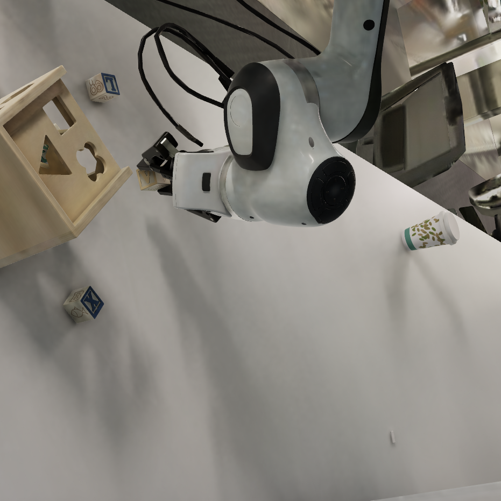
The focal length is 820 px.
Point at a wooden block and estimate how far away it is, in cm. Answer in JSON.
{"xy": [100, 85], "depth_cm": 112.0}
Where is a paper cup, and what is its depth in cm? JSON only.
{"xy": [422, 234], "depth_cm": 195.3}
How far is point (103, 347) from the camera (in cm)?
101.2
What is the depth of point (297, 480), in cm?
129.3
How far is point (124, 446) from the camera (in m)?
0.993
